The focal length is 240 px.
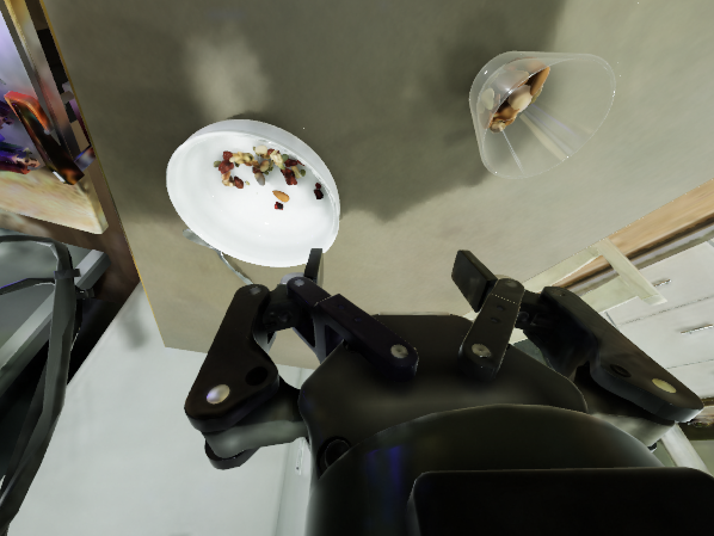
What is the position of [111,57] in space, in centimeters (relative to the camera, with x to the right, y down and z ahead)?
(-20.7, -17.7, 20.2)

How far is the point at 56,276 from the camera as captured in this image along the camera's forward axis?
0.086 metres

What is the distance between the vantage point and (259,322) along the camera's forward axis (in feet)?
0.309

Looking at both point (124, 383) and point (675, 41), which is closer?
point (675, 41)

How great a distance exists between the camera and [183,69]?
0.208m

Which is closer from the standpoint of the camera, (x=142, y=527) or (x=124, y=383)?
(x=142, y=527)

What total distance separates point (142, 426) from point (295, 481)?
71.4 centimetres

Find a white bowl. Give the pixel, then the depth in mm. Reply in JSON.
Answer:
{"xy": [192, 171], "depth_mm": 242}

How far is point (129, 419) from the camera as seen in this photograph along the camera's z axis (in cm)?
105.8

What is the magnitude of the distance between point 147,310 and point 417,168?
162.0 centimetres

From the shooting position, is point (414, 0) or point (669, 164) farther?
point (669, 164)

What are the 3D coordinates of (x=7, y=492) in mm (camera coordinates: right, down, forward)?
(-94, 60, 65)

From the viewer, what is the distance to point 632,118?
0.235 metres

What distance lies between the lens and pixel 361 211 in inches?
12.83

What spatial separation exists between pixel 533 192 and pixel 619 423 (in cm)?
29.9

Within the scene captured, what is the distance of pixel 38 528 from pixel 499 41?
172.8cm

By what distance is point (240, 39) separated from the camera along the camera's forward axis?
0.193 metres

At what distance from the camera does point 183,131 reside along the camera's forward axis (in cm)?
24.8

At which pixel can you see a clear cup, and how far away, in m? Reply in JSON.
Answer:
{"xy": [566, 112], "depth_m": 0.182}
